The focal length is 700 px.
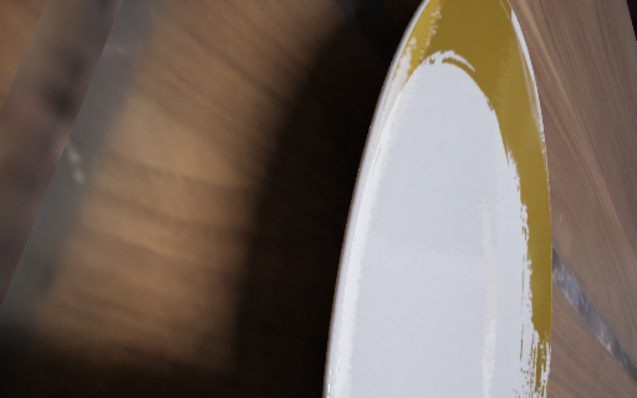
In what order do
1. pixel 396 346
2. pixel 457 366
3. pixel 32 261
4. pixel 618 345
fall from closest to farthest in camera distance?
pixel 32 261
pixel 396 346
pixel 457 366
pixel 618 345

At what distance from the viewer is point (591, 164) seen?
19.39 inches

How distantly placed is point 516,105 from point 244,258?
0.602 feet

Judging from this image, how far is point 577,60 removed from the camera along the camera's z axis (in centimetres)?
45.1

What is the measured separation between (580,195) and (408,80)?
0.309 meters

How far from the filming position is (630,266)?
63.5 cm

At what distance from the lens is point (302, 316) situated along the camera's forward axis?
0.647ft

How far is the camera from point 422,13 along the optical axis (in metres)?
0.179

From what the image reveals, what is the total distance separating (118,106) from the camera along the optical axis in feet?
0.460

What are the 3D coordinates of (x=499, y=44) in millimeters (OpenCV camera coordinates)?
(72, -61, 278)

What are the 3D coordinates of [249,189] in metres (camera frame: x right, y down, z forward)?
(-0.017, -0.002, 0.176)

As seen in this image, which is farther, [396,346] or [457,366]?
[457,366]

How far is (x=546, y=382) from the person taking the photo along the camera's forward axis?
0.360m

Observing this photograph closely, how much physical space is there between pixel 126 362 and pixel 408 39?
9.9 centimetres

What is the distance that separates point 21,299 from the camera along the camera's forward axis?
4.86 inches

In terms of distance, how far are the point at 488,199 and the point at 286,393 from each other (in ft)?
0.511

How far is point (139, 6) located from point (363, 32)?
0.305ft

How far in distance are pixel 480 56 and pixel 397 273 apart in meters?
0.102

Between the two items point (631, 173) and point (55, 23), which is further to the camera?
point (631, 173)

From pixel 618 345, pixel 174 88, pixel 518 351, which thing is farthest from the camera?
pixel 618 345

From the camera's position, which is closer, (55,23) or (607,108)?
(55,23)

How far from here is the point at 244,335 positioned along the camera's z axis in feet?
0.576

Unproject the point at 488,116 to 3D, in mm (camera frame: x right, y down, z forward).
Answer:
(72, -35, 295)
